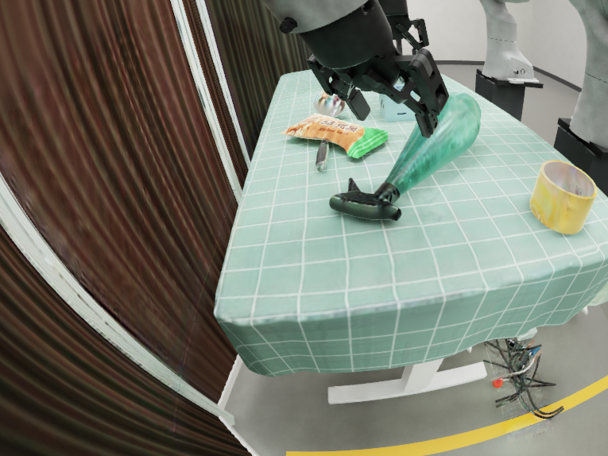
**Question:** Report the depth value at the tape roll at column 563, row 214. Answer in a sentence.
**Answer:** The depth of the tape roll at column 563, row 214 is 0.255 metres.

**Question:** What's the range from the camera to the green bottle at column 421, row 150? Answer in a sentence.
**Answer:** Looking through the camera, the green bottle at column 421, row 150 is about 0.356 metres away.

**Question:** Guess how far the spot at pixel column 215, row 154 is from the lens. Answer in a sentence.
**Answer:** The depth of the spot at pixel column 215, row 154 is 0.767 metres.

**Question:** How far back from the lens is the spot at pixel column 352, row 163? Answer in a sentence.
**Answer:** Measured from the camera, the spot at pixel column 352, row 163 is 0.466 metres away.

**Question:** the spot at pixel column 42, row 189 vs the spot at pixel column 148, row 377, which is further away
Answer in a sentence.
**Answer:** Ranking the spot at pixel column 42, row 189 and the spot at pixel column 148, row 377 by depth, the farther comes out as the spot at pixel column 148, row 377.

